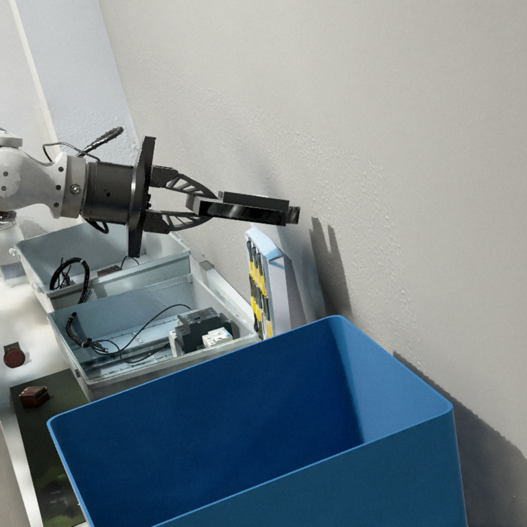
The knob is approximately 4 centimetres in width.
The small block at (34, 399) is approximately 5 centimetres in width.
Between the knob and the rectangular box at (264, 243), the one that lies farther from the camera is the knob.
